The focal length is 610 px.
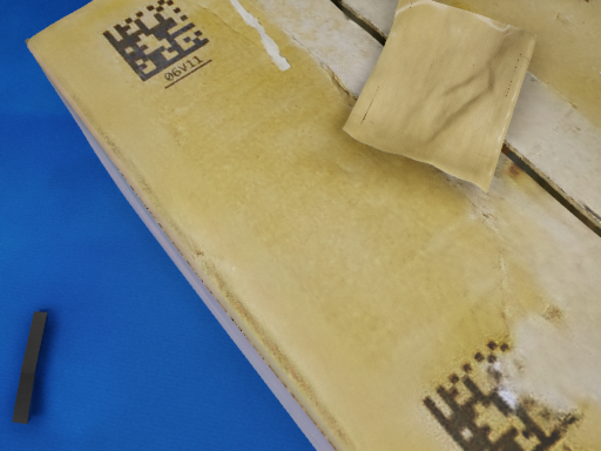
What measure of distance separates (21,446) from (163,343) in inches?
3.07

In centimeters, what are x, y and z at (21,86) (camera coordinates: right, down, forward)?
(-17.0, -8.5, 37.4)

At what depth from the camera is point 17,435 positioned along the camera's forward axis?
28.5cm

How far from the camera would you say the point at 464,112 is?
20.2 centimetres

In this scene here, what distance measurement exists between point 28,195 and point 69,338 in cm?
8.9

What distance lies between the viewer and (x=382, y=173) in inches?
7.93

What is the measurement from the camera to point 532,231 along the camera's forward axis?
190 millimetres

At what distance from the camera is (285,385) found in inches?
7.07

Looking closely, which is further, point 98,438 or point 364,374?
point 98,438

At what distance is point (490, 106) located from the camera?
0.20 metres

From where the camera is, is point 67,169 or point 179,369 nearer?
point 179,369

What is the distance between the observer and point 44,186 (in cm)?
34.2

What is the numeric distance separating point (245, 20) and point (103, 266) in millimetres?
154

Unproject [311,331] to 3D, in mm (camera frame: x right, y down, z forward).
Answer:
(3, 31, 180)

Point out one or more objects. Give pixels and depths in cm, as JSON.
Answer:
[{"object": "small black block", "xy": [28, 375], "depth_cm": 29.2}]

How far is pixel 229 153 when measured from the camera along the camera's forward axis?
0.21m

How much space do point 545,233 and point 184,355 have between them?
0.591 feet

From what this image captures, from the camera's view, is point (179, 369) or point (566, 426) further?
point (179, 369)
